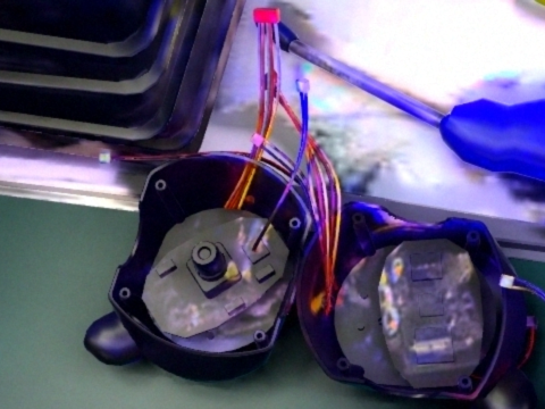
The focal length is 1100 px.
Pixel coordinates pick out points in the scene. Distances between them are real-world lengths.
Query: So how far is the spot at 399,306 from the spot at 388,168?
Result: about 75 mm
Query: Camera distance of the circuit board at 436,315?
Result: about 451 mm
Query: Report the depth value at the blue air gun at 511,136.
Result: about 477 mm
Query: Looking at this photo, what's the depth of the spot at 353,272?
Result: about 478 mm
